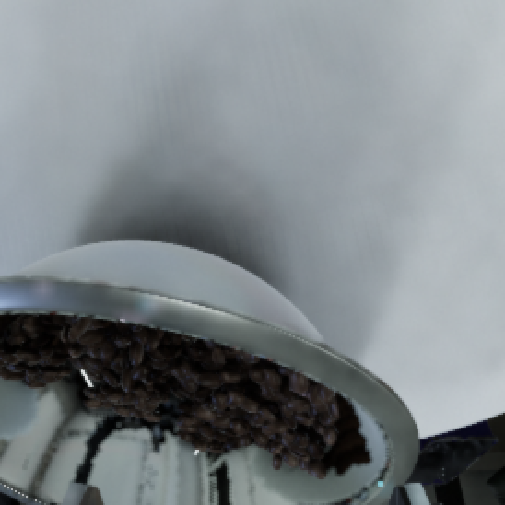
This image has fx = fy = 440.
left or right of the gripper, the spot at (365, 129)?
a: right
b: left
-> a
Figure out the distance from the fingertips to the spot at (257, 76).
a: 33.9 in
b: 17.6 in
c: 9.2 in
d: 4.8 in
-> d
What lateral correction lines the TCP up with the spot at (199, 295), in inches?
-> Left by 0.5 in
What up/down adjustment of the end effector, in its own frame, centers it on the spot at (365, 129)?
a: up by 3.6 in
b: down by 3.6 in
-> a
Along the direction of approach, how far does the spot at (365, 129) lie ahead of the tips?
a: 2.4 in
b: 5.2 in
-> a
on the wrist cam picture how far up or down is the spot at (199, 295) from where the fingers aim
a: up by 2.1 in
b: down by 2.1 in
-> a
